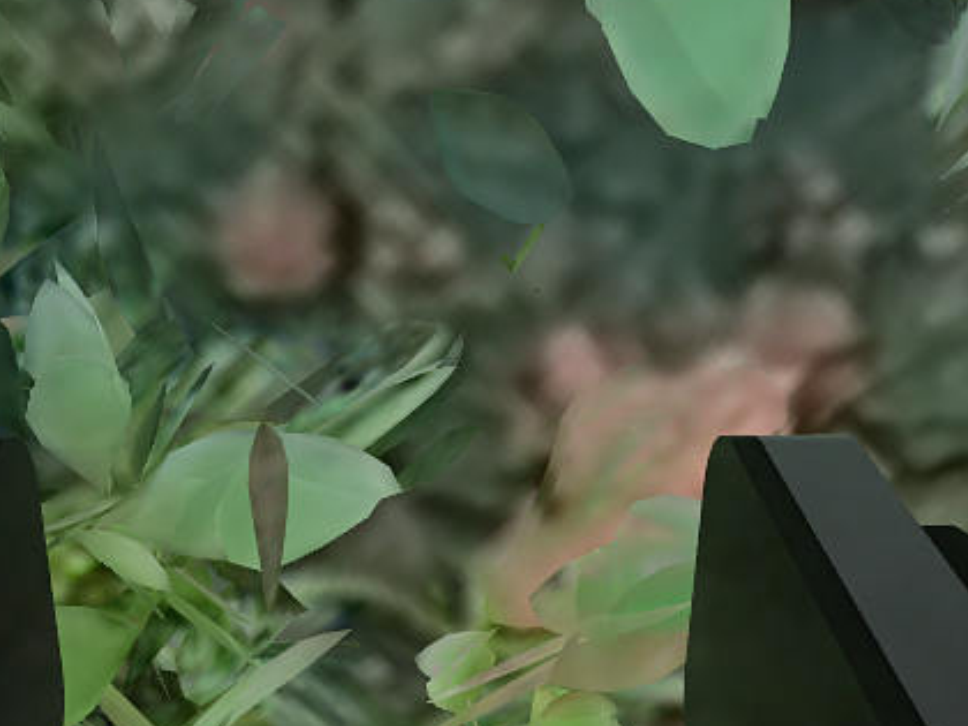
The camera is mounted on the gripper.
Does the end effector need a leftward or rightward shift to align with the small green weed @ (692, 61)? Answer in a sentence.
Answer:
The small green weed @ (692, 61) lies to the gripper's right.
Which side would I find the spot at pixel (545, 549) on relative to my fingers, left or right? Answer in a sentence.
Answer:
Aligning the TCP with the spot at pixel (545, 549) requires a shift to the right.
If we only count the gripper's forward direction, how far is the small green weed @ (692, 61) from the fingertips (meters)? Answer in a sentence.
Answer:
The axial distance from the jaws to the small green weed @ (692, 61) is 0.05m.
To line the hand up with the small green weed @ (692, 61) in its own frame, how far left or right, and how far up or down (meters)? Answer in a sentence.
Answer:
The sideways and vertical offset from the gripper's axis to the small green weed @ (692, 61) is 0.02m to the right and 0.02m up.
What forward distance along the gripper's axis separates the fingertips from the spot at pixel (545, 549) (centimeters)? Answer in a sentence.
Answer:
Looking down the gripper's axis, the fingertips are behind the spot at pixel (545, 549) by 7cm.
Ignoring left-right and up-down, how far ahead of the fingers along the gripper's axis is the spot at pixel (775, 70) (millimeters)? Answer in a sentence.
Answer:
Along where the gripper points, the separation between its tips and the spot at pixel (775, 70) is 54mm.
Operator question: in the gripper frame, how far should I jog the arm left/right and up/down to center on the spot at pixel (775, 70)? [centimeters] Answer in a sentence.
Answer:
To center the spot at pixel (775, 70) on the tool axis, the gripper moves 3cm to the right and 2cm up.
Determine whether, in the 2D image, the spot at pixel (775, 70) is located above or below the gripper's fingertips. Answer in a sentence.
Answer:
The spot at pixel (775, 70) appears above the gripper's fingertips in the 2D image.
